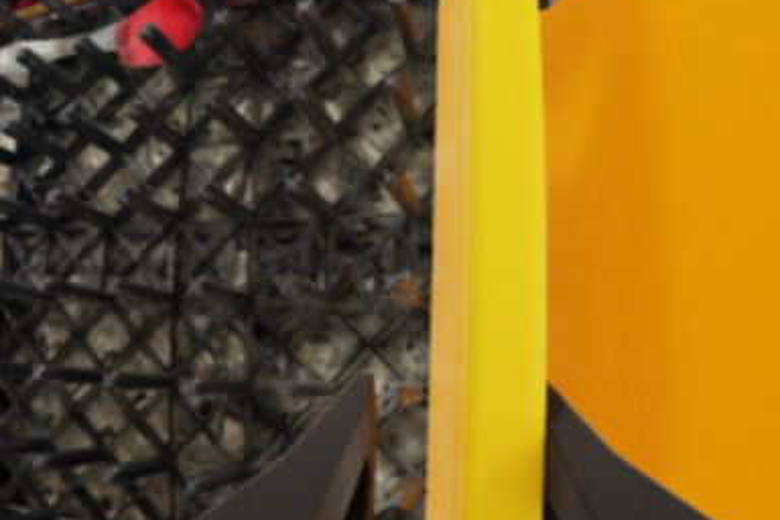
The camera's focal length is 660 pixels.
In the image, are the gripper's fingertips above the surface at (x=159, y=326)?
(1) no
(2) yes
1
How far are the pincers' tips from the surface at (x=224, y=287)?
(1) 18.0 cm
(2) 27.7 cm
2
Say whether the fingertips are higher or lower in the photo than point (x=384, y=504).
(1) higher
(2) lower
1
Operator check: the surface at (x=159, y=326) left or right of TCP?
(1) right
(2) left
2
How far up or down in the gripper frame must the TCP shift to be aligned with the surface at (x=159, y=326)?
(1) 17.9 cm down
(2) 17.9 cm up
1
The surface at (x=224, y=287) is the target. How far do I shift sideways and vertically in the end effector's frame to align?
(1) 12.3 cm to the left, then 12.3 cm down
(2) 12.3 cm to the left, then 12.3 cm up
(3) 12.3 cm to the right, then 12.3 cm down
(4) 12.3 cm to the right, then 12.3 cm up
1
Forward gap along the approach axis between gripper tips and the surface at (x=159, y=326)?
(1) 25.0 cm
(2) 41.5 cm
1
